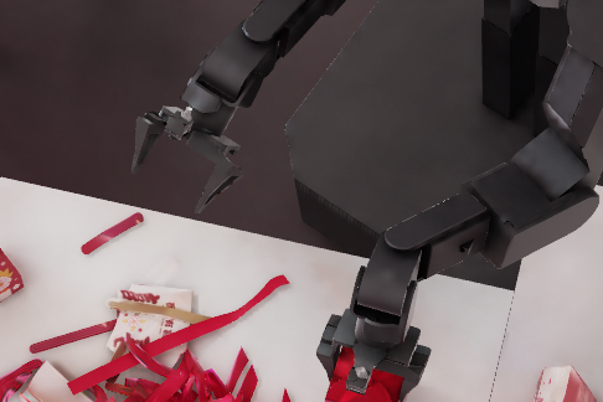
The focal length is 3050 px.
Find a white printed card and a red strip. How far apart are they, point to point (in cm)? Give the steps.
White printed card: pixel (163, 326), depth ≈ 407.5 cm
Red strip: pixel (174, 340), depth ≈ 406.4 cm
Offset across the image ≈ 2.4 cm
Depth offset = 407.5 - 406.4 = 1.1 cm
Straight-line distance = sqrt(offset across the image^2 + depth offset^2) = sqrt(2.4^2 + 1.1^2) = 2.6 cm
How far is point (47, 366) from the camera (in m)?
4.065
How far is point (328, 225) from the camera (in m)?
4.784
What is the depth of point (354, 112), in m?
4.695
